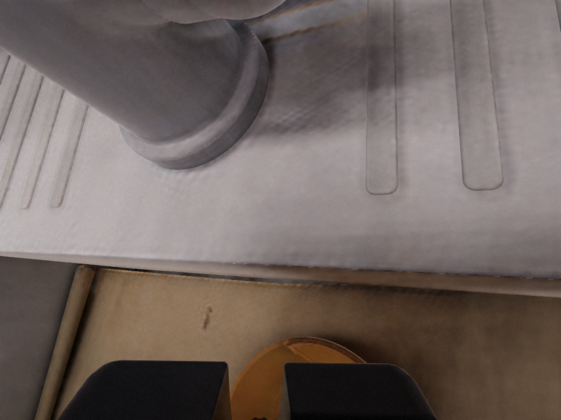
- Going by depth from the camera, is pixel (87, 230) the nearer one relative to pixel (508, 25)? Return a boolean.
- False
- For the log: distance between pixel (463, 78) and pixel (167, 250)? A rough figure will do.
- About 8cm
- What's the depth to pixel (430, 294)? A rough figure will do.
- About 14cm
- From this vantage point, how far off is pixel (167, 250)? A rough figure will do.
- About 8cm
- Could you estimate how far pixel (89, 141) is from the camera? A rough figure will do.
- About 11cm
- Of pixel (463, 78) and pixel (5, 206), which is a longer way from the camera?
- Pixel (5, 206)
- Q: distance between pixel (5, 206) and pixel (87, 230)? A rough figure will do.
- About 5cm
